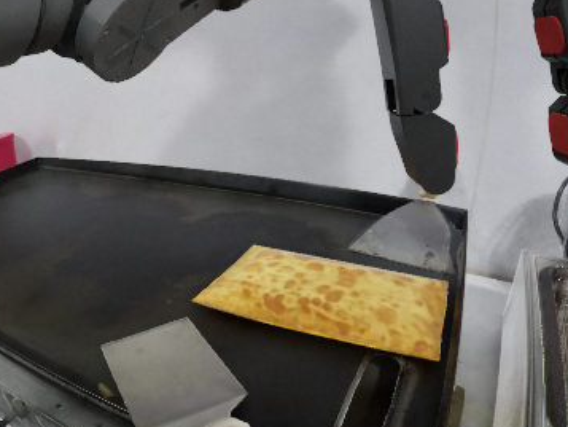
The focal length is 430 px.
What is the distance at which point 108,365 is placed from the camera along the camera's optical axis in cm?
28.6

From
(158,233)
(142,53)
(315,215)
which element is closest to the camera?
(142,53)

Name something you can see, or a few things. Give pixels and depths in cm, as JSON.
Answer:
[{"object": "wide steel scraper", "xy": [416, 222], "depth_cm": 49.9}, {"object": "fried golden pastry", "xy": [298, 305], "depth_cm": 33.9}]

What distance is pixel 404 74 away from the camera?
248 millimetres

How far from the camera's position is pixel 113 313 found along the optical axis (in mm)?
351

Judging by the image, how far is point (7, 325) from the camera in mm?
325

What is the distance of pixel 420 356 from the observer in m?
0.29

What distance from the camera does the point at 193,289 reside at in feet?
1.28

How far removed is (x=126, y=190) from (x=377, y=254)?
16.29 inches

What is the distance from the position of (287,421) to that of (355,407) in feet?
0.22

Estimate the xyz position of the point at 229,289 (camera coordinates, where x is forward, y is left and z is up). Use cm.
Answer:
(36.5, 4.6, -6.5)

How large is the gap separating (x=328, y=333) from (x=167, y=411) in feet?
0.43

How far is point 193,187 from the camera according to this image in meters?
0.66

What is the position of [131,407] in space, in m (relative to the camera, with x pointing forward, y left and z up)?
(0.250, 0.100, -0.125)

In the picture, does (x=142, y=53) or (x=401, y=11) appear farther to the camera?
(x=142, y=53)

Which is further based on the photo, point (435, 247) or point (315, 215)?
point (315, 215)

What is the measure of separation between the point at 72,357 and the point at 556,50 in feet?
1.39

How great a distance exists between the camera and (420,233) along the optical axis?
0.48 meters
